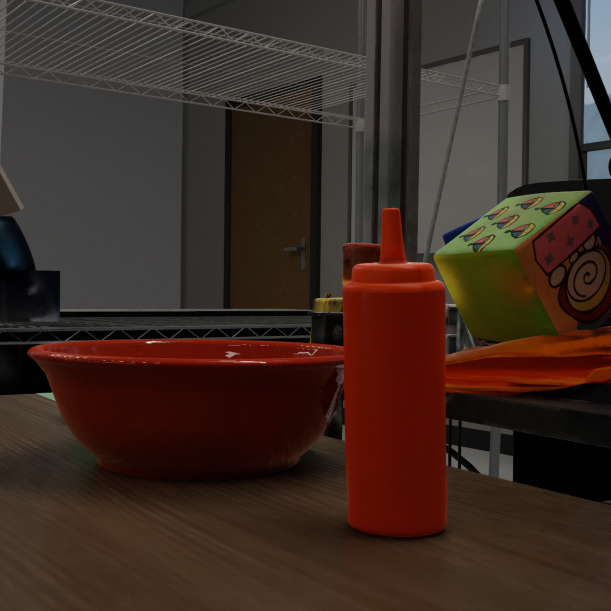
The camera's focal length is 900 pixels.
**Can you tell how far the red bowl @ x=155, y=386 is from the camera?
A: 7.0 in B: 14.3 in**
B

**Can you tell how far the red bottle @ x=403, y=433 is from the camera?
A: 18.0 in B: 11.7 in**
B

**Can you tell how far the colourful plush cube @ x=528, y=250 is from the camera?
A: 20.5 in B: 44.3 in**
A

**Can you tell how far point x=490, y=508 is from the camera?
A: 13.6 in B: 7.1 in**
A

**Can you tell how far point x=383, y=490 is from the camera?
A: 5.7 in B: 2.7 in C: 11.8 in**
C

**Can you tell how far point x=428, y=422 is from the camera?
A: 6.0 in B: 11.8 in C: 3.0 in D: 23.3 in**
B

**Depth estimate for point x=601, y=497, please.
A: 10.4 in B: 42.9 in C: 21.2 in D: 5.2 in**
C

